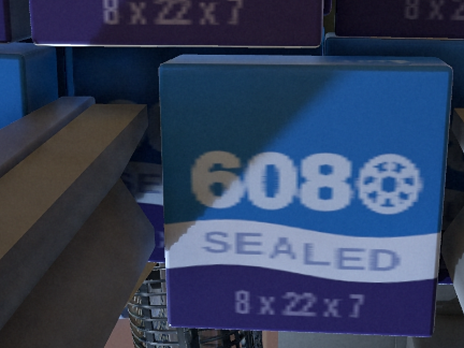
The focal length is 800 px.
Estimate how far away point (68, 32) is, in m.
0.10
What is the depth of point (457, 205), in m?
0.11
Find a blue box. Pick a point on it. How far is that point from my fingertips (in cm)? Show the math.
Where the fingertips would meet: pixel (297, 178), depth ≈ 11.3 cm
Blue box: pixel (337, 193), depth ≈ 10.1 cm
Ahead = object depth - fingertip depth = 10.1 - 11.3 = -1.2 cm
Right of the fingertips ≈ 0.5 cm
Down from the fingertips ≈ 0.3 cm
Total distance = sqrt(ahead^2 + right^2 + down^2) = sqrt((-1.2)^2 + 0.5^2 + 0.3^2) = 1.3 cm
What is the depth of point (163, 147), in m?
0.10
